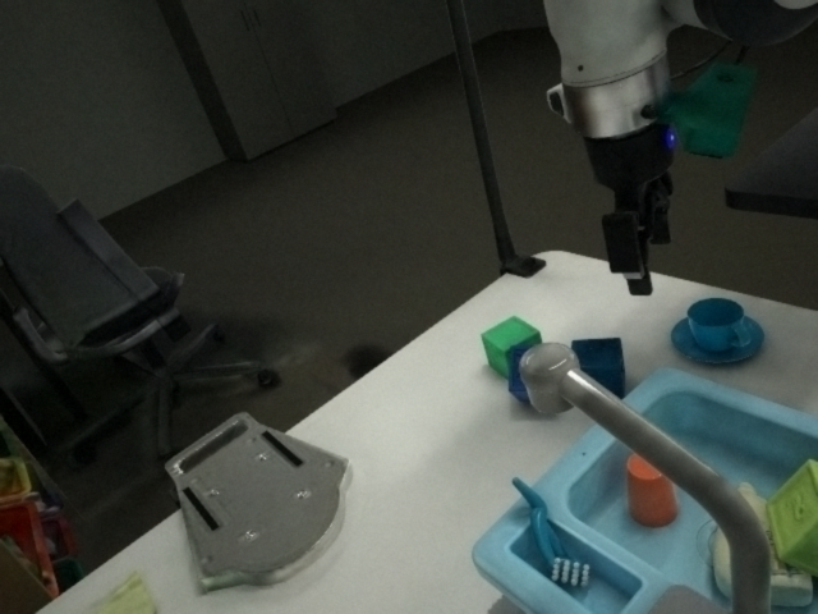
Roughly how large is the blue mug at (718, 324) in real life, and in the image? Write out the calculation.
Actual size ≈ 6.4 cm
Opposite edges: (712, 298), (724, 350)
Apparent size = sqrt((724 - 712)^2 + (350 - 298)^2) = 53 px
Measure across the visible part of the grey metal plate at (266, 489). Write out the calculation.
Actual size ≈ 19.5 cm
Opposite edges: (185, 523), (352, 465)
Apparent size = sqrt((352 - 185)^2 + (523 - 465)^2) = 177 px
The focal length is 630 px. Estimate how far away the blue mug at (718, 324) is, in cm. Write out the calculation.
Depth = focal length * actual size / apparent size = 630 * 6.4 / 53 = 76.1 cm
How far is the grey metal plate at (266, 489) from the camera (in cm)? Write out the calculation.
Depth = focal length * actual size / apparent size = 630 * 19.5 / 177 = 69.4 cm
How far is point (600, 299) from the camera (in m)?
0.88
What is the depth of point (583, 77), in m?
0.52
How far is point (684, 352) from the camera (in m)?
0.73
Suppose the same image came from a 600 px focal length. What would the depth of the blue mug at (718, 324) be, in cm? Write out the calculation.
Depth = focal length * actual size / apparent size = 600 * 6.4 / 53 = 72.5 cm
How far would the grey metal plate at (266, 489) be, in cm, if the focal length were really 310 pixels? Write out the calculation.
Depth = focal length * actual size / apparent size = 310 * 19.5 / 177 = 34.2 cm
